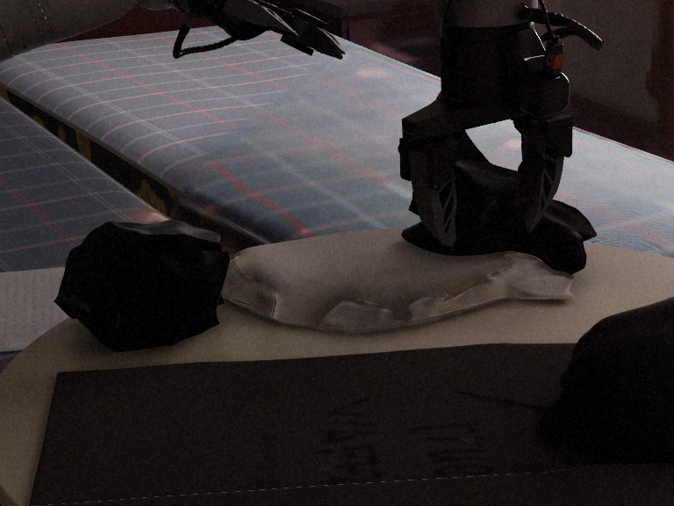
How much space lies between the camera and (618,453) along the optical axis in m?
1.43

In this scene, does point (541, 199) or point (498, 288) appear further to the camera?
point (498, 288)

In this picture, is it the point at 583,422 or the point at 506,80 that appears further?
the point at 583,422

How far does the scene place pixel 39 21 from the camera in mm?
1974

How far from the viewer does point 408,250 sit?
1911mm

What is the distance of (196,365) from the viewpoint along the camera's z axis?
167.1 centimetres

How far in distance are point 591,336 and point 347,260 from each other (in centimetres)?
43.1

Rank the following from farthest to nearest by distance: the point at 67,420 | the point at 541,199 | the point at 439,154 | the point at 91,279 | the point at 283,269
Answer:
the point at 283,269 → the point at 91,279 → the point at 67,420 → the point at 541,199 → the point at 439,154

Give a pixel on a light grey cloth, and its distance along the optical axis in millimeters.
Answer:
[308,287], 1813 millimeters

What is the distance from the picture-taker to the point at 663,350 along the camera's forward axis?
1.48 metres

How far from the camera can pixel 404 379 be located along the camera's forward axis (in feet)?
5.32

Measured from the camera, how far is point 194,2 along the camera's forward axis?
195.7 centimetres

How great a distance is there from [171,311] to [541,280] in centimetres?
38.2

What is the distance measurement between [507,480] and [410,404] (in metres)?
0.18

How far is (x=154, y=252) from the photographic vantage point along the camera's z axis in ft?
5.70

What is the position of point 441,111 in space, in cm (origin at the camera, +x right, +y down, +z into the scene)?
(7.6, -10.3, 130.3)

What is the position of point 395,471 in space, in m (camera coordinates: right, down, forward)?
(0.047, 0.176, 1.448)

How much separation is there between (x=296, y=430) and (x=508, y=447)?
183 mm
